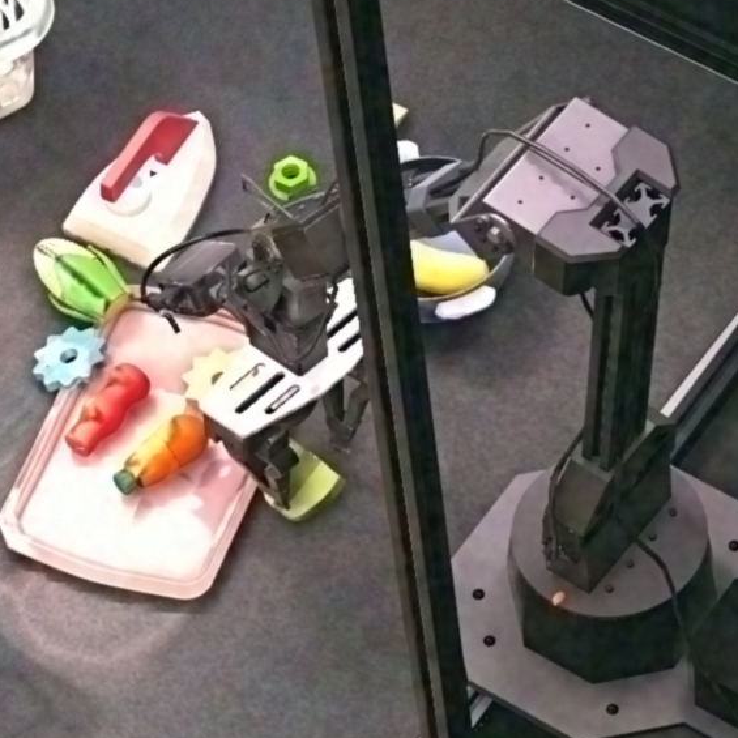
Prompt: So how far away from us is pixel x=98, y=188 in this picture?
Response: ~3.0 m.

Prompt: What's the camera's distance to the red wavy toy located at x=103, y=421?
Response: ~2.9 m.

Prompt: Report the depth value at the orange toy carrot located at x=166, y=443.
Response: ~2.9 m.

